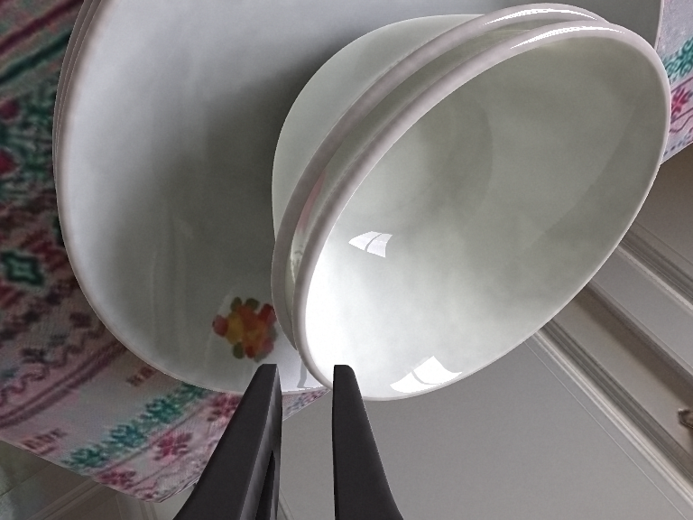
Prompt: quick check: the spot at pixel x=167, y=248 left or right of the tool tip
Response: left

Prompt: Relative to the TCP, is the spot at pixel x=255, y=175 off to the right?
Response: No.

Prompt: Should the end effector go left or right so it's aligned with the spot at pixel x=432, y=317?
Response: right

